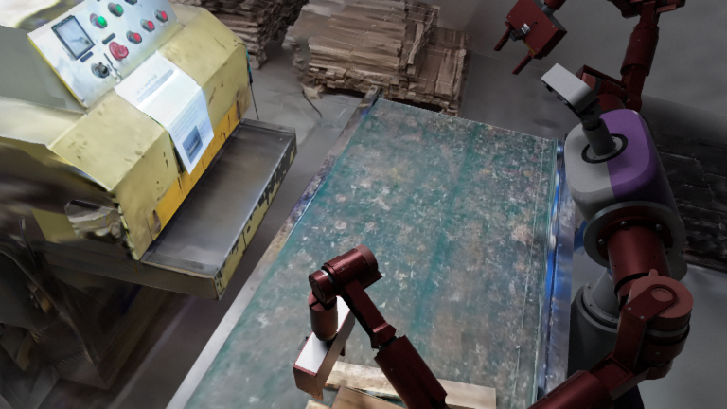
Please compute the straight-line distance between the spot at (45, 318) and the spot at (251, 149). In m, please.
approx 0.77 meters
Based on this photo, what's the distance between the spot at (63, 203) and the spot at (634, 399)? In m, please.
It comes to 1.73 meters.
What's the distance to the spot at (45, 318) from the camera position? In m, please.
The spot at (45, 318) sits about 1.44 meters away.
